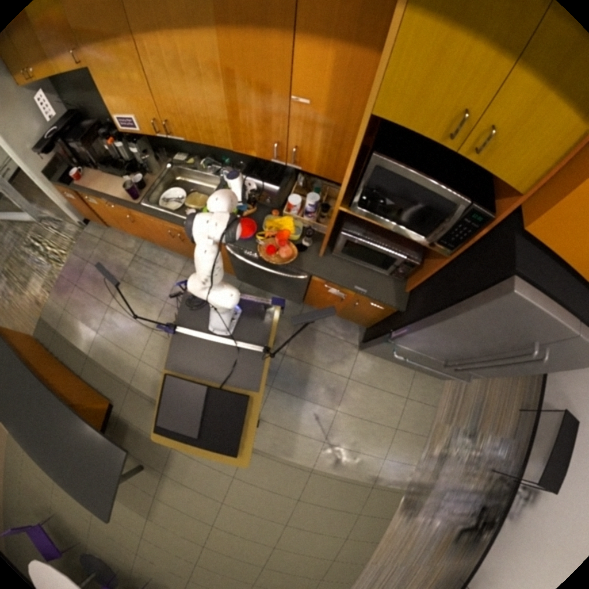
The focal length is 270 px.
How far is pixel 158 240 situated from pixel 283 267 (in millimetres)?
1354

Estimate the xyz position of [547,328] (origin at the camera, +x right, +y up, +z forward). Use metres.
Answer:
(0.938, -0.125, 0.691)

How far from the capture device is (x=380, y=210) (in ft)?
3.336

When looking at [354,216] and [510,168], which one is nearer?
[510,168]

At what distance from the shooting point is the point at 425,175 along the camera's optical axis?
0.764 meters

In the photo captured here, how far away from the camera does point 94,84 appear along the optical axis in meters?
1.221

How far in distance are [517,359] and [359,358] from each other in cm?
148.9

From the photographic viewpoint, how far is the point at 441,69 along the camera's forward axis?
429mm

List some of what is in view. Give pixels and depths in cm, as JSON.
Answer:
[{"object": "cabinet door", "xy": [435, 91], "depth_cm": 49.4}]

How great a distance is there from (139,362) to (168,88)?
85.89 inches

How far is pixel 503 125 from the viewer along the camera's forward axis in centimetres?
47.1

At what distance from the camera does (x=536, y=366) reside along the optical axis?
102.7 cm

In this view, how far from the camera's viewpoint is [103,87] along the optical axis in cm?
94.7

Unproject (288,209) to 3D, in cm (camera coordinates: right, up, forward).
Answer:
(-3.7, 51.6, 159.8)

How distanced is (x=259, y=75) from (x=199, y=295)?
95.9 centimetres

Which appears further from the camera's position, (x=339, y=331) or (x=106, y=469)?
(x=339, y=331)

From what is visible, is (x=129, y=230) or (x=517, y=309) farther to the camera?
(x=129, y=230)

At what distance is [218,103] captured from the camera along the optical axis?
0.981 m
